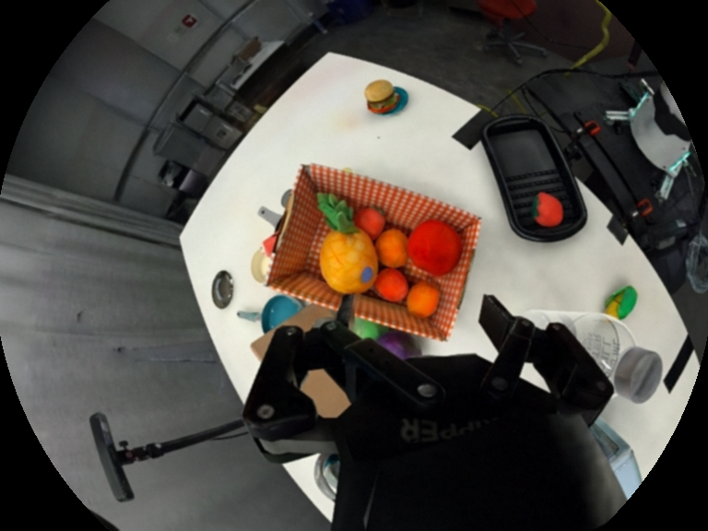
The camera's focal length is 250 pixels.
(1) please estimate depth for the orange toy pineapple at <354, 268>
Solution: 32.2 centimeters
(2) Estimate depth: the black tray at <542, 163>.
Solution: 34.0 centimeters
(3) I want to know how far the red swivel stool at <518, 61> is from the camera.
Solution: 99.6 centimeters
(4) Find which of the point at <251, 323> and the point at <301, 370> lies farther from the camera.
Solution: the point at <251, 323>
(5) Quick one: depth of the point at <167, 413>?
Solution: 68.0 centimeters
